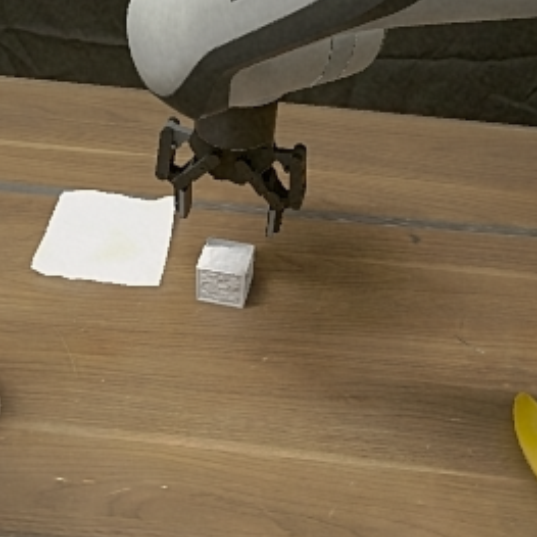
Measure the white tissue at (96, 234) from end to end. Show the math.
True size ≈ 14.8 cm
Opposite edges: (47, 229), (169, 242)
Size in the image = √((169 - 47)² + (242 - 229)²) = 123 px
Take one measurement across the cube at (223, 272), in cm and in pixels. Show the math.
True size ≈ 7.1 cm
Opposite edges: (218, 303), (229, 241)
Size in the image = √((229 - 218)² + (303 - 241)²) = 63 px
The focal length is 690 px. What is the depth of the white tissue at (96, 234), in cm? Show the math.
Depth = focal length × true size / size in the image = 690 × 14.8 / 123 = 83.0 cm
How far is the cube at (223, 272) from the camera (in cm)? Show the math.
Depth = focal length × true size / size in the image = 690 × 7.1 / 63 = 77.8 cm
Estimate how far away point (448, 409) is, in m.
0.700
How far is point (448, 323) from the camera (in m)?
0.780
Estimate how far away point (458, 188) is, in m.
0.950
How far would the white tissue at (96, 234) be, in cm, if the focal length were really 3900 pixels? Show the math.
Depth = focal length × true size / size in the image = 3900 × 14.8 / 123 = 469.3 cm
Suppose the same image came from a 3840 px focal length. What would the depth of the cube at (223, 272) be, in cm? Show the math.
Depth = focal length × true size / size in the image = 3840 × 7.1 / 63 = 432.8 cm
